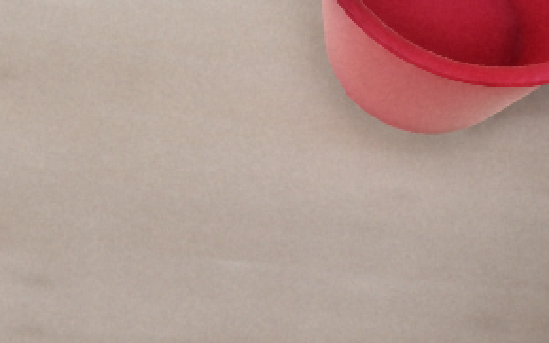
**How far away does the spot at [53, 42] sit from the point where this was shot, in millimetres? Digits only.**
349

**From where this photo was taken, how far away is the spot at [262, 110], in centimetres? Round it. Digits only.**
35

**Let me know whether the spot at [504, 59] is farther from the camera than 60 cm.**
No

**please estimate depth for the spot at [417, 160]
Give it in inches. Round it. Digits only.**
14

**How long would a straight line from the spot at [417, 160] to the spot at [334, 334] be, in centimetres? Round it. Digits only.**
5

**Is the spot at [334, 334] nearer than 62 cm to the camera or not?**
Yes

